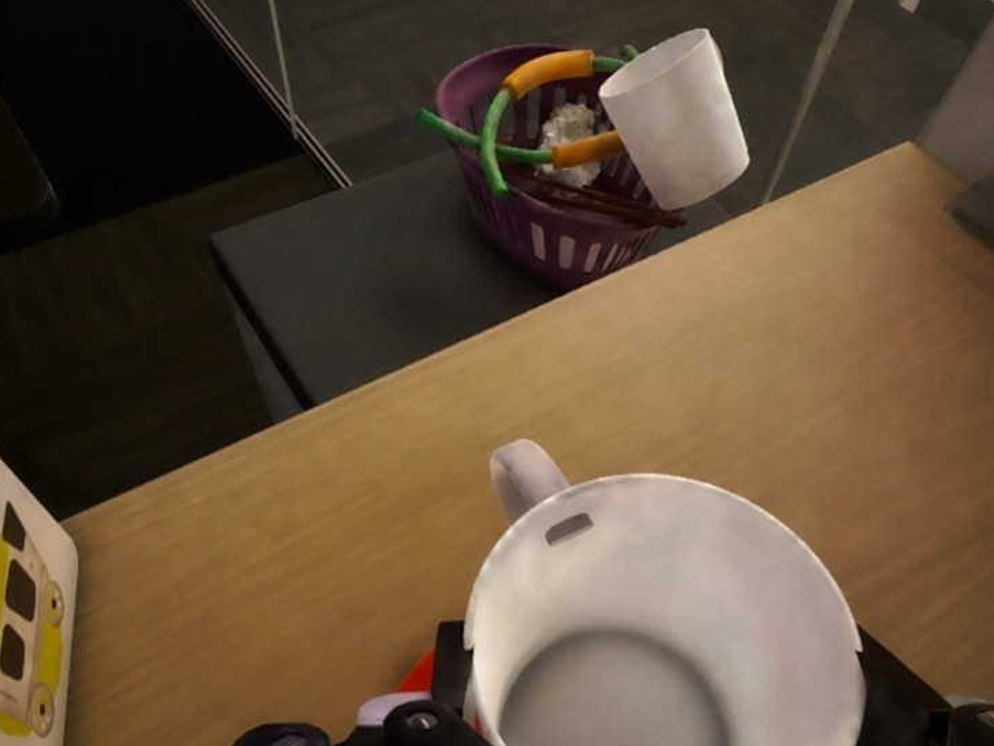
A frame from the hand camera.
fingertip centering move for the white cup at x=660, y=108 = right: 7 cm, up: 19 cm
the white cup at x=660, y=108 z-depth = 46 cm
